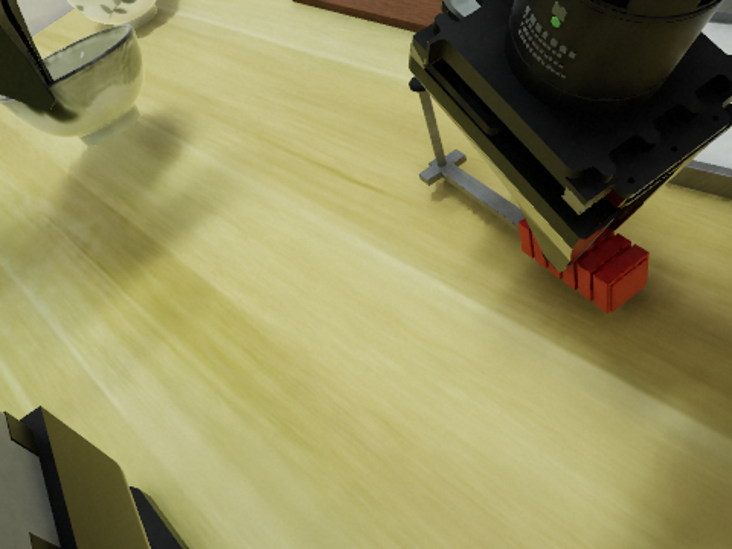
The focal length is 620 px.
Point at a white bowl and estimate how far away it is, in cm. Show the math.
Pixel: (99, 72)
Endpoints: (25, 123), (143, 65)
Apparent size = sqrt((143 - 25)**2 + (123 - 65)**2) = 131 px
Real size ~ 9.7 cm
Depth = focal length * real size / apparent size = 620 * 9.7 / 131 = 45.9 cm
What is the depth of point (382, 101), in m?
0.476
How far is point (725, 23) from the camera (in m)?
0.402
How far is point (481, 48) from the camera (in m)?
0.216
